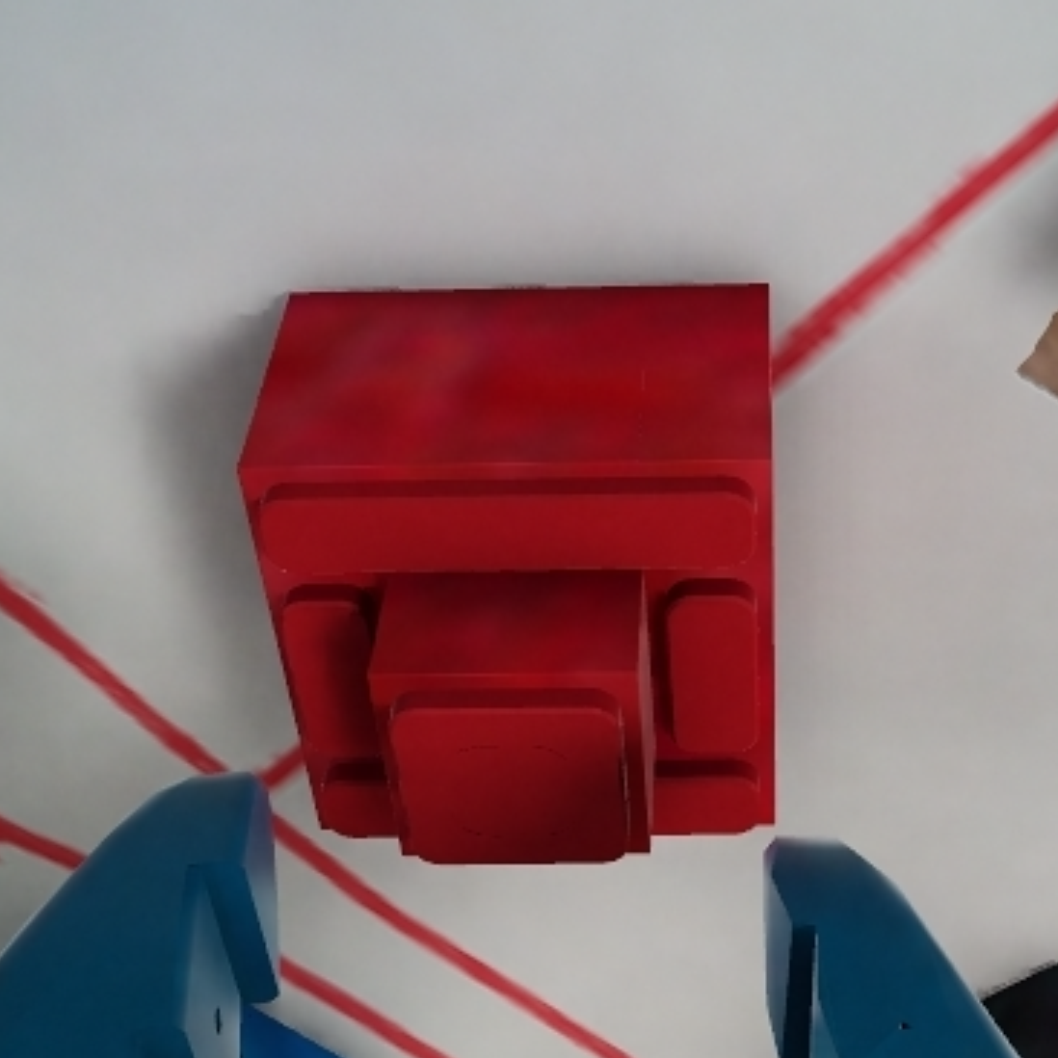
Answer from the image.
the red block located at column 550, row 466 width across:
3 cm.
